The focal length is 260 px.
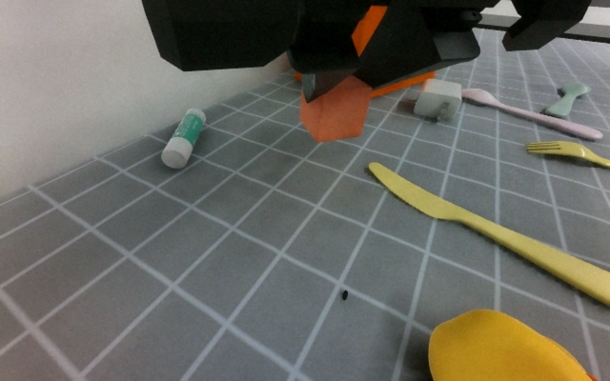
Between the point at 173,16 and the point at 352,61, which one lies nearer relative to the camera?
the point at 173,16

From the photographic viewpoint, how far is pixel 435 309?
134mm

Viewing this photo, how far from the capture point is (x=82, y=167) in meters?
0.217

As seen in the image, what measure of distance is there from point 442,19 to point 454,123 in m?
0.208

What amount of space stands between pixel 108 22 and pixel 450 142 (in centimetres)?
32.5

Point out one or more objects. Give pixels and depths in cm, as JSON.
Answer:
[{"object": "salmon cube", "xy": [325, 115], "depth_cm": 16.1}, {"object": "pink spoon", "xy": [481, 96], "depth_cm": 33.4}, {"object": "green spoon", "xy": [562, 111], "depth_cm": 31.2}, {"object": "yellow knife", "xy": [563, 267], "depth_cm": 14.8}, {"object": "yellow fork", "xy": [566, 148], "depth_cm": 23.9}, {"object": "white power adapter", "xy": [430, 99], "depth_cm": 29.4}]

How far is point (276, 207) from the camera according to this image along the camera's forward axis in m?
0.187

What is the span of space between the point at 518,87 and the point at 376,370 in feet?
1.559

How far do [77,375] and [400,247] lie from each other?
17.1 centimetres

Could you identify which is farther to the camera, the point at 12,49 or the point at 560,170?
the point at 560,170

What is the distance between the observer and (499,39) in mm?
669

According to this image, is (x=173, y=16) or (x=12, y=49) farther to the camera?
(x=12, y=49)

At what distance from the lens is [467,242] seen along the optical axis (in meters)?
0.167

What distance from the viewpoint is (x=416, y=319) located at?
13.0 cm

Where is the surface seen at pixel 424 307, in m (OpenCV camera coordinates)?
(0.063, 0.061, 0.135)

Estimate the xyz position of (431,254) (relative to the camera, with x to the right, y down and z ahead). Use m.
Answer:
(0.079, 0.040, 0.160)

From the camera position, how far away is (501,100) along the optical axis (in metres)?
0.355

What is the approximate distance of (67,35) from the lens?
0.190m
